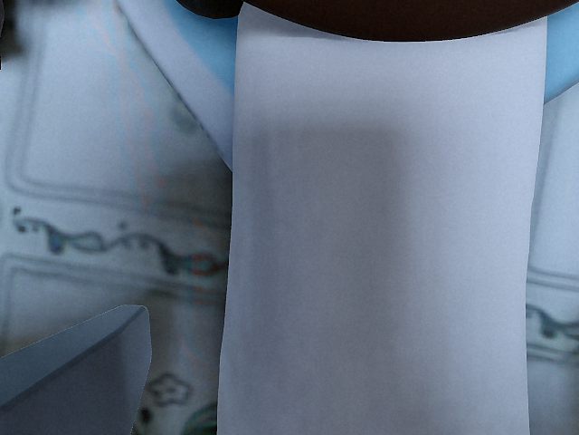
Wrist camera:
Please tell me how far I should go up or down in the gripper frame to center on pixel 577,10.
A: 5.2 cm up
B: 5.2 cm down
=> A
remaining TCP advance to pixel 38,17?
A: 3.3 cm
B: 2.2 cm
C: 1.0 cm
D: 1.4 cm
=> A
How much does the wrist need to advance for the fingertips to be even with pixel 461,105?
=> 1.1 cm.
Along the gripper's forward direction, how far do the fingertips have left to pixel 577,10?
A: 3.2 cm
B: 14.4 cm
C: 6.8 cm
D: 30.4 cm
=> A
